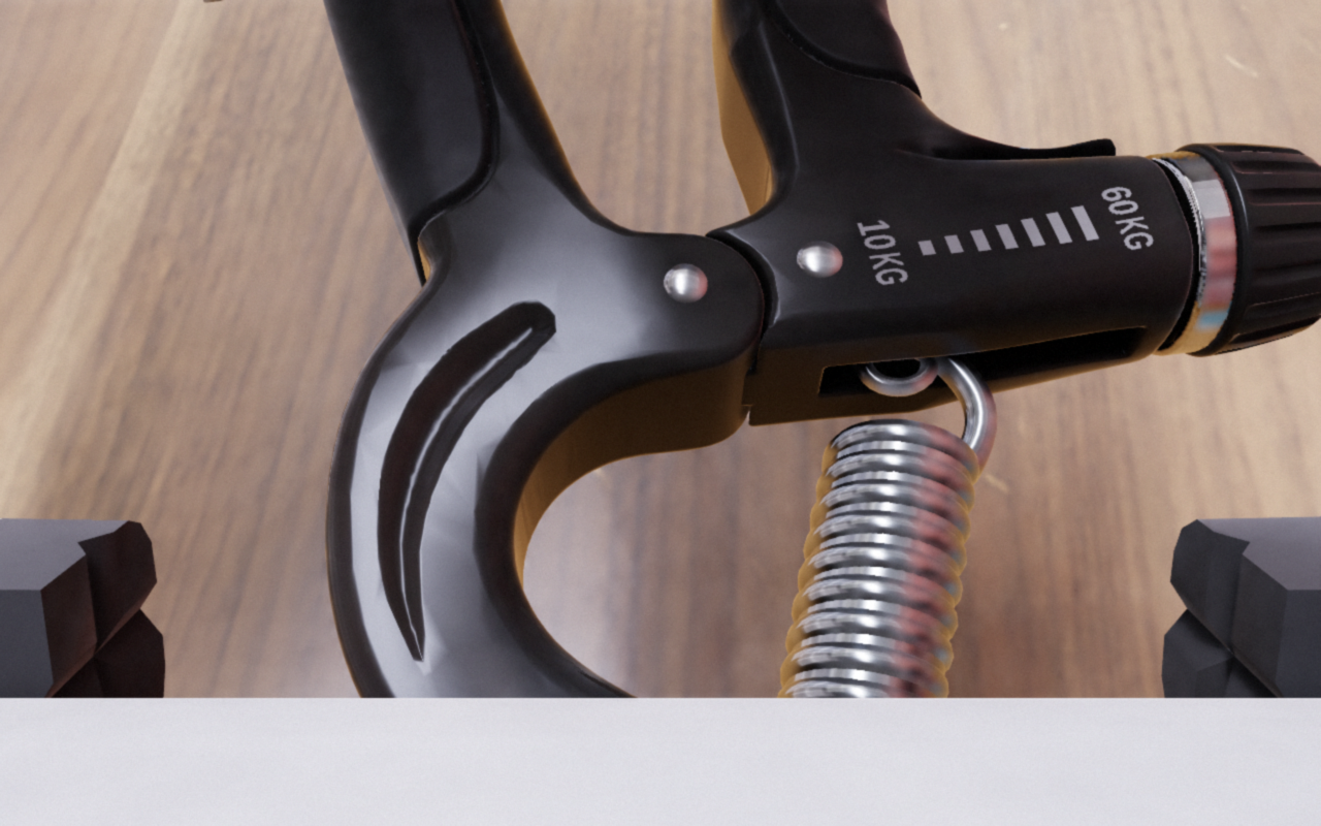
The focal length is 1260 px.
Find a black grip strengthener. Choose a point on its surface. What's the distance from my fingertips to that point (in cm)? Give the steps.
Where the fingertips would meet: pixel (663, 602), depth: about 10.1 cm
Black grip strengthener: pixel (437, 481), depth: about 10.8 cm
Forward = object depth - fingertip depth = 10.8 - 10.1 = 0.7 cm
Right of the fingertips: about -1.9 cm
Down from the fingertips: about -0.9 cm
Distance = sqrt(forward^2 + right^2 + down^2) = sqrt(0.7^2 + (-1.9)^2 + (-0.9)^2) = 2.2 cm
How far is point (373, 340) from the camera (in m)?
0.257
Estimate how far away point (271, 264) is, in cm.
26.6
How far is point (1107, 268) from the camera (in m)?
0.118
